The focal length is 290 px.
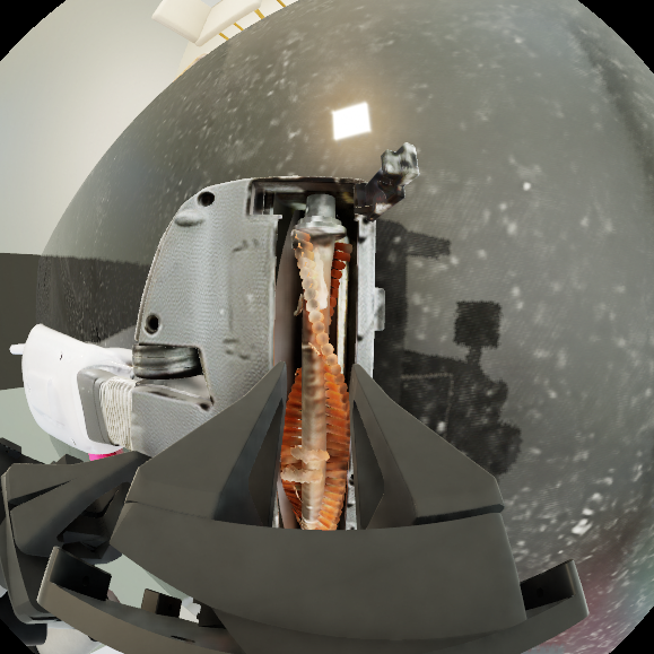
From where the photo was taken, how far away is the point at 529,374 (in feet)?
0.362

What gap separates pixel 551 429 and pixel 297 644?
0.136m

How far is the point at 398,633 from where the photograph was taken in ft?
0.078

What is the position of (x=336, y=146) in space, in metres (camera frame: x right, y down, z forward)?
(0.006, -0.109, 0.154)

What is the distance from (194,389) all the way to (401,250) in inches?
4.75

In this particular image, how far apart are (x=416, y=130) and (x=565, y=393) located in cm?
15.3

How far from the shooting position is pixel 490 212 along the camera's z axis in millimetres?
117

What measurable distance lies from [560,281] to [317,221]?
0.113m

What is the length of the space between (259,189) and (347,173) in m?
0.059

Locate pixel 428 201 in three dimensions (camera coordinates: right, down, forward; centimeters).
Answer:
(5.0, -6.3, 13.1)

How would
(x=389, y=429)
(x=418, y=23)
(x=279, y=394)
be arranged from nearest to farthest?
(x=389, y=429)
(x=279, y=394)
(x=418, y=23)

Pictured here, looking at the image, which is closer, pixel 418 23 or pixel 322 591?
pixel 322 591

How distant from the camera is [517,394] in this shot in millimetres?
113

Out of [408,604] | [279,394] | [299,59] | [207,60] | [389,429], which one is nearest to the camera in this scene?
[408,604]

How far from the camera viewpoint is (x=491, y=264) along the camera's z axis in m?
0.118

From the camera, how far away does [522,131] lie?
0.104 metres

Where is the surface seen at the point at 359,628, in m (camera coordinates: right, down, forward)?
(0.005, 0.042, 0.025)

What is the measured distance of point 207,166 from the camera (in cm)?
21.0

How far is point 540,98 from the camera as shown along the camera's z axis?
0.095m

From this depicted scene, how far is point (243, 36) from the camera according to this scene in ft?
0.657

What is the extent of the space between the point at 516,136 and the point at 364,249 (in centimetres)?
10.6

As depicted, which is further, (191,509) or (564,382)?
(564,382)

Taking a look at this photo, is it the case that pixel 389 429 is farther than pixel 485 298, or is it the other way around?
pixel 485 298
